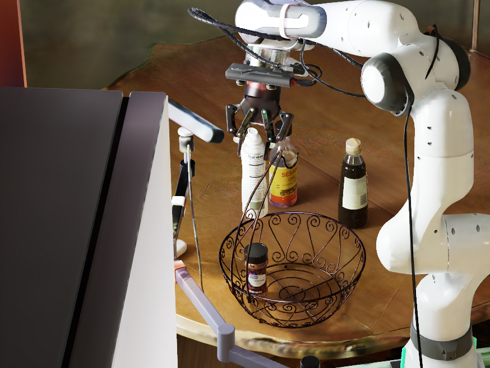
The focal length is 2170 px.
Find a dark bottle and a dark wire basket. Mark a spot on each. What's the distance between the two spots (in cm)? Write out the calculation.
Dark bottle: at (358, 185), depth ≈ 464.8 cm
Dark wire basket: at (238, 290), depth ≈ 436.5 cm
Gap in the image plane ≈ 32.5 cm
Depth gap = 464.8 − 436.5 = 28.3 cm
Distance = √(gap in the image plane² + depth gap²) = √(32.5² + 28.3²) = 43.1 cm
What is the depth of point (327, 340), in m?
4.422
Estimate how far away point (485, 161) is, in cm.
491.5
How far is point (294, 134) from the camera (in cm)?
500.1
